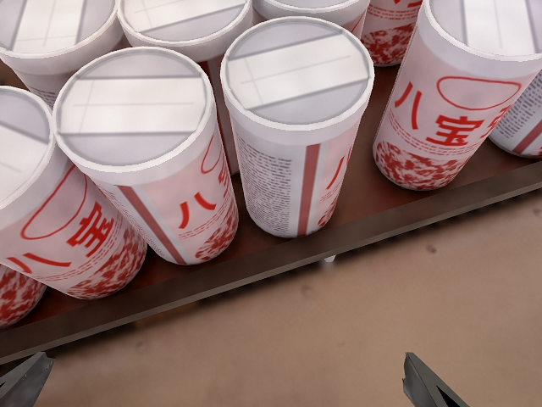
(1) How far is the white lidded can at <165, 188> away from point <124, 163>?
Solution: The real-world distance between the white lidded can at <165, 188> and point <124, 163> is approximately 0.021 metres.
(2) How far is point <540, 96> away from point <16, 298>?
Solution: The real-world distance between point <540, 96> and point <16, 298> is approximately 0.338 metres.
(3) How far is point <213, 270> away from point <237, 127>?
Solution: The real-world distance between point <213, 270> and point <237, 127> is approximately 0.105 metres.
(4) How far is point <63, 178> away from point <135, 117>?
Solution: The real-world distance between point <63, 178> and point <135, 117> is approximately 0.039 metres.
